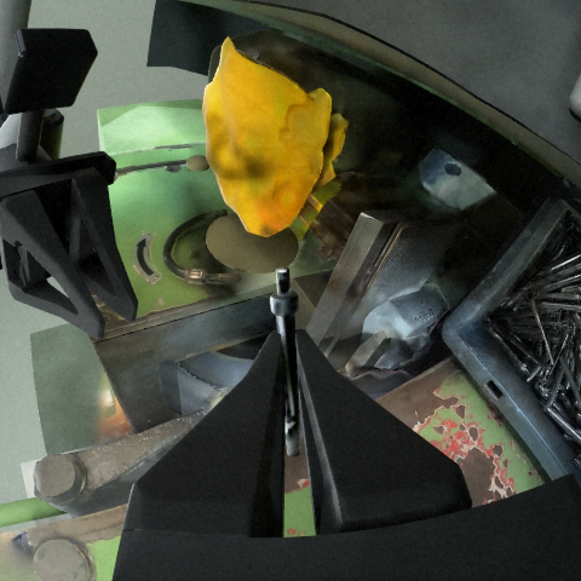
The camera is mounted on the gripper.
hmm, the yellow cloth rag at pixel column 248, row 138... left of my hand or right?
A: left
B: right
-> A
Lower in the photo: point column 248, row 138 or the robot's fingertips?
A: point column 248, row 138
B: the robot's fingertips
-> B
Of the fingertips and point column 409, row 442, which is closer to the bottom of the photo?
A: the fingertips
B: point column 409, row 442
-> B
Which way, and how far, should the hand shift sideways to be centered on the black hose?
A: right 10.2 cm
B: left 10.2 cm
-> B
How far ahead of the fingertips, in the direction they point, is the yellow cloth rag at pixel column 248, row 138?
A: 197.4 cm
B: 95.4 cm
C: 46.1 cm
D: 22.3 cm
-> D
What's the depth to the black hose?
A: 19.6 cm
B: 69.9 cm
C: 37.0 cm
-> C
